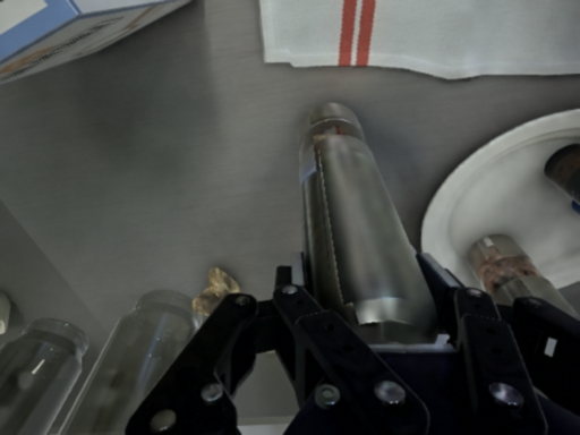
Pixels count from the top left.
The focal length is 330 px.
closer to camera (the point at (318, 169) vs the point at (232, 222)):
The point at (318, 169).
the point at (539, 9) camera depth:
241 mm.
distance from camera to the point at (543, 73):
262 mm.
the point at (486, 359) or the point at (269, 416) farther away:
The point at (269, 416).
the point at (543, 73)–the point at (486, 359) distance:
281 mm.
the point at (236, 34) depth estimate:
258 mm.
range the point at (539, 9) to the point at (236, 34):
225 mm.
